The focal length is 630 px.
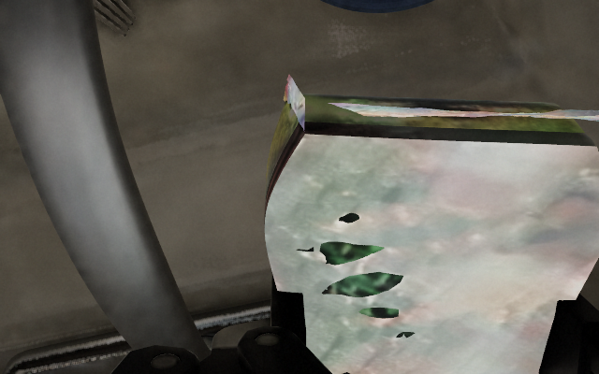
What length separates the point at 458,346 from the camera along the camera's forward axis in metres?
0.146

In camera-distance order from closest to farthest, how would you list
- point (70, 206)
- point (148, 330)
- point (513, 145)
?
point (513, 145) < point (70, 206) < point (148, 330)

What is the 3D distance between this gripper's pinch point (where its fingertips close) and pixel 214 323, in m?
0.195

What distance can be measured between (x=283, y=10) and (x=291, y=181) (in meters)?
0.370

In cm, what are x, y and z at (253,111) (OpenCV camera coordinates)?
(-3.6, -5.9, 49.5)

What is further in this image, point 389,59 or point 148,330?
point 389,59

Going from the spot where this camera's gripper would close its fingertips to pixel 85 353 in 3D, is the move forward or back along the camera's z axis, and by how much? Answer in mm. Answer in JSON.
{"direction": "forward", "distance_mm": 184}

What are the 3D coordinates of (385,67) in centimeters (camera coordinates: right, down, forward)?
(6.5, -9.1, 47.9)

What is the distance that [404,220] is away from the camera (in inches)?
5.04

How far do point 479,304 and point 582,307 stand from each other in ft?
0.069

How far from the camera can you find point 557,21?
407mm

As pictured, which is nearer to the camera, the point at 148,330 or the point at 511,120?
the point at 511,120

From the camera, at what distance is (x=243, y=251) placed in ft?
1.193

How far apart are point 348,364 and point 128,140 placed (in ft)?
1.298

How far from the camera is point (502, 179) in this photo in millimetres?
124

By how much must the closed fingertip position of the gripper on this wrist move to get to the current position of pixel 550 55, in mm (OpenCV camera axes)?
(143, -117, 259)

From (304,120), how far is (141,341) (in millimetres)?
142

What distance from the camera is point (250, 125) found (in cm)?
49.3

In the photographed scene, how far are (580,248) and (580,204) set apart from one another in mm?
10

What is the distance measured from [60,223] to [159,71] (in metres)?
0.336

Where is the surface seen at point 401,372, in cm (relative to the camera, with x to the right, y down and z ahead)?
(2.4, 4.4, 15.1)

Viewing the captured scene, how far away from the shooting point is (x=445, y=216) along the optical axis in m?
0.127

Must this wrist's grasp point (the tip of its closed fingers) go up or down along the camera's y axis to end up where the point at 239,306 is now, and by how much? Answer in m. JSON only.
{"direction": "down", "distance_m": 0.038}

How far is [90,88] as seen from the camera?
0.148 meters

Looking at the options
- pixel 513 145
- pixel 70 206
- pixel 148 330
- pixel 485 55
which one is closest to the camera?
pixel 513 145

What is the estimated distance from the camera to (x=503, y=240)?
5.09 inches

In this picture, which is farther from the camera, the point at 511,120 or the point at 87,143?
the point at 87,143
